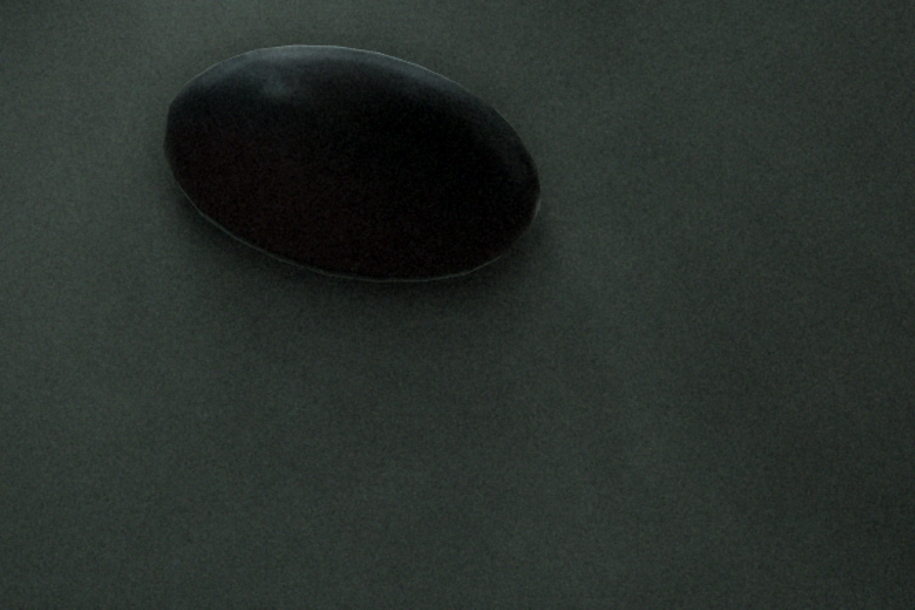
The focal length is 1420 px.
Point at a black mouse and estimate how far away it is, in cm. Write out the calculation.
Location: (460, 177)
Opposite edges: (163, 136), (539, 190)
Span in pixels = sqrt((539 - 163)^2 + (190 - 136)^2) = 380 px
Actual span: about 9.7 cm
Distance from the camera = focal length * actual span / span in pixels = 1420 * 9.7 / 380 = 36.2 cm
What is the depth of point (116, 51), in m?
0.390
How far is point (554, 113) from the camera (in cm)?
40.5
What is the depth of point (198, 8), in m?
0.403
